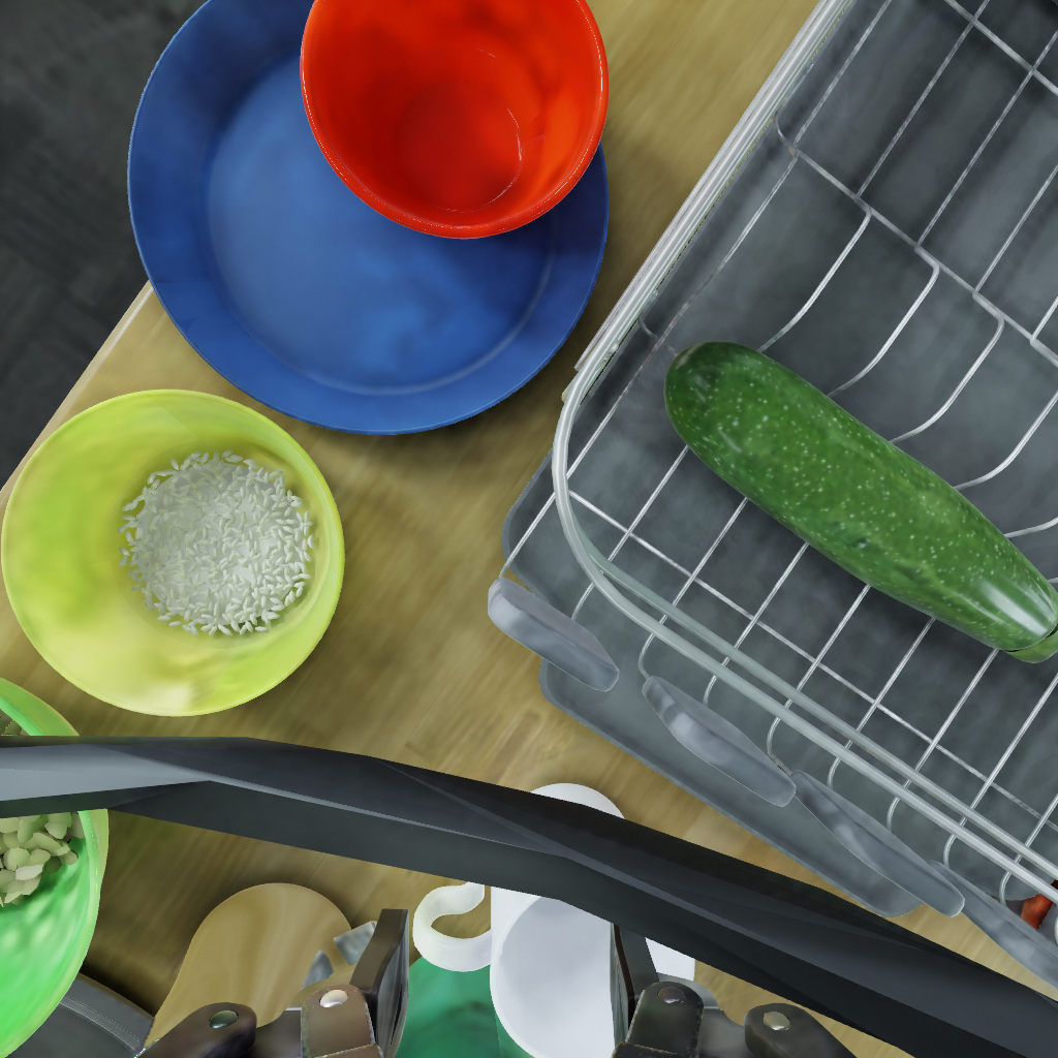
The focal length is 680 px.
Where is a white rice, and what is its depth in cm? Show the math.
Position in the image: (197, 553)
Endpoints: (145, 581), (303, 504)
Span in the image = √((303 - 145)² + (581 - 504)²) = 176 px
Physical span ≈ 7.3 cm
Depth = focal length × physical span / span in the image = 680 × 7.3 / 176 = 28.2 cm
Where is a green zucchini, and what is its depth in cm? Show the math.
Position in the image: (739, 417)
Endpoints: (827, 557), (903, 451)
Span in the image = √((903 - 827)² + (557 - 451)²) = 130 px
Physical span ≈ 4.3 cm
Depth = focal length × physical span / span in the image = 680 × 4.3 / 130 = 22.5 cm
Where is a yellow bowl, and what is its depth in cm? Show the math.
Position in the image: (110, 442)
Endpoints: (173, 389), (173, 716)
Span in the image = 716 - 389 = 327 px
Physical span ≈ 12.0 cm
Depth = focal length × physical span / span in the image = 680 × 12.0 / 327 = 25.0 cm
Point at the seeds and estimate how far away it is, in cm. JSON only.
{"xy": [16, 875], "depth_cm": 28.0}
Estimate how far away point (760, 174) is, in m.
0.274
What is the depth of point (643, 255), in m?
0.305
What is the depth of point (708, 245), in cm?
27.6
